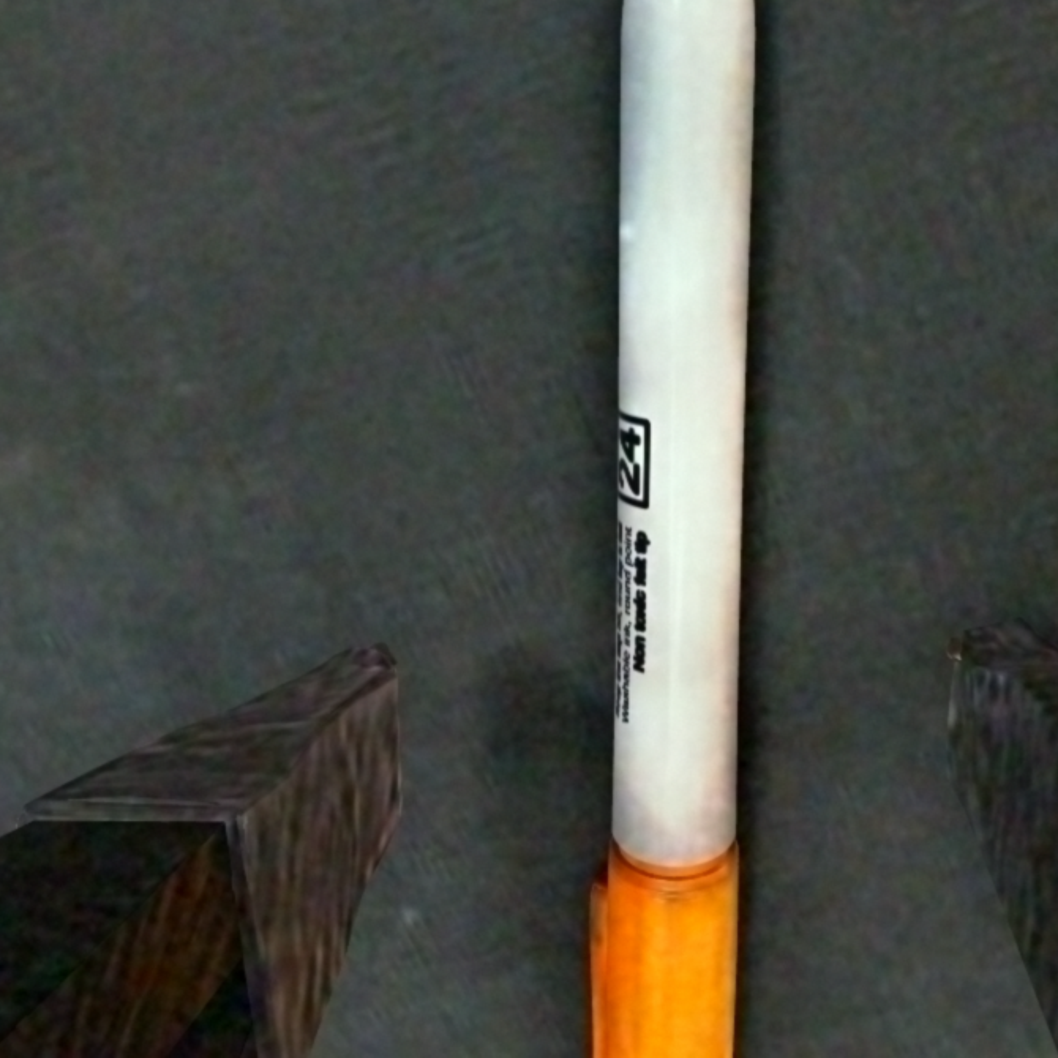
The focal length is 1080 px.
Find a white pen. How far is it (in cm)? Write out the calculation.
Position in the image: (657, 814)
Edges: (619, 378), (745, 379)
Size in the image = sqrt((745 - 619)^2 + (379 - 378)^2) = 126 px
Real size: about 1.1 cm
Depth = focal length * real size / size in the image = 1080 * 1.1 / 126 = 9.4 cm
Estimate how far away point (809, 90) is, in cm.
9.7
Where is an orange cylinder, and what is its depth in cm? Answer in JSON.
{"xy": [640, 937], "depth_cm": 10.6}
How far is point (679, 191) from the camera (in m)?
0.09
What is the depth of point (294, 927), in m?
0.07
